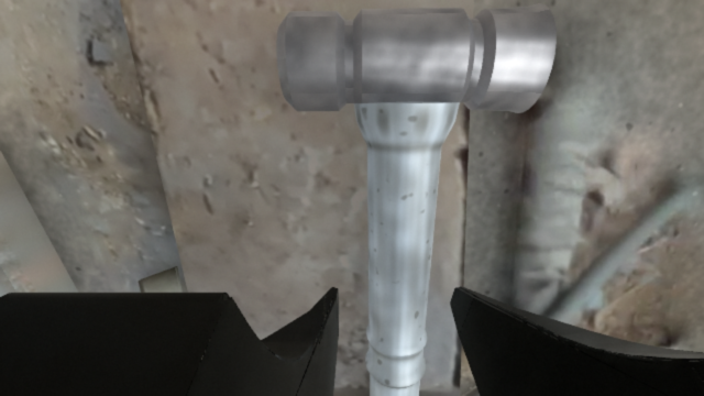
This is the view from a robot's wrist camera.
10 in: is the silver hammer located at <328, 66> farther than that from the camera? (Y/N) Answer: N
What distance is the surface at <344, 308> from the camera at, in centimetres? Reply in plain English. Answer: The surface at <344, 308> is at a depth of 17.6 cm.
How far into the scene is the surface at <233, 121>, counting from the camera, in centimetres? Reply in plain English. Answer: Measured from the camera, the surface at <233, 121> is 14.9 cm away.
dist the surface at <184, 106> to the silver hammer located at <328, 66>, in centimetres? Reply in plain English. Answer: The Euclidean distance from the surface at <184, 106> to the silver hammer located at <328, 66> measures 8.0 cm.
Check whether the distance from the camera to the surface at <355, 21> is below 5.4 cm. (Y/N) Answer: N
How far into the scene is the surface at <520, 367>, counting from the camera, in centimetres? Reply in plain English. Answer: Along the camera's viewing axis, the surface at <520, 367> is 8.3 cm out.
